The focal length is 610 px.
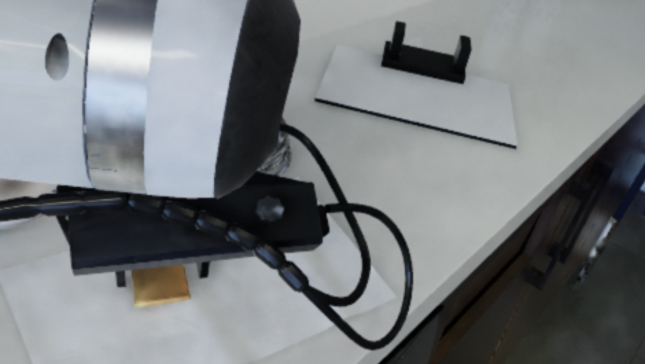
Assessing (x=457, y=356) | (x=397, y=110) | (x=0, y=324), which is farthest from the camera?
(x=457, y=356)

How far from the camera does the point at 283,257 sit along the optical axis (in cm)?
33.2

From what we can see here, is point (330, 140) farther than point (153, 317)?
Yes

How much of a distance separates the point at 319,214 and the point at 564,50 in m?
0.915

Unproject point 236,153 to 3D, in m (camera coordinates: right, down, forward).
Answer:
(-0.031, -0.010, 0.224)

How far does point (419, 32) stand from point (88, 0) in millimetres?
917

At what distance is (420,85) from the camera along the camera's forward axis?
87.8cm

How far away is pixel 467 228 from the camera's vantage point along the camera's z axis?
2.081 ft

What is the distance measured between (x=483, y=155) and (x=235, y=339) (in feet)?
1.387

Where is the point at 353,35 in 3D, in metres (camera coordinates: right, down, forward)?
(0.051, -0.239, 1.007)

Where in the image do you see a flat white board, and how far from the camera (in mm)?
(364, 80), 863 mm

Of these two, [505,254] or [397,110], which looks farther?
[505,254]

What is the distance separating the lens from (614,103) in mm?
951

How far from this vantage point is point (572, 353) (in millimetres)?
1670

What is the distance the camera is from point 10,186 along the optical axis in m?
0.582

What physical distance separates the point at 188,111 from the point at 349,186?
1.516 ft

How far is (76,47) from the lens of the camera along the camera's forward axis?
0.200 meters

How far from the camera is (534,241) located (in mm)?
983
